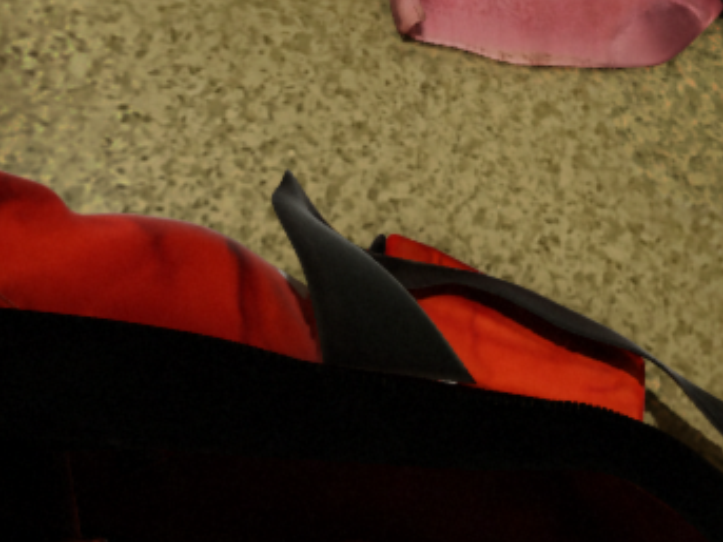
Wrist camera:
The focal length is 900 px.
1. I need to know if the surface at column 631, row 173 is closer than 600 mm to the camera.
yes
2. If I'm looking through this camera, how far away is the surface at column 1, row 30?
Depth: 321 mm.
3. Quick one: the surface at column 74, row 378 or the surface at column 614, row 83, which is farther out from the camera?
That would be the surface at column 614, row 83.
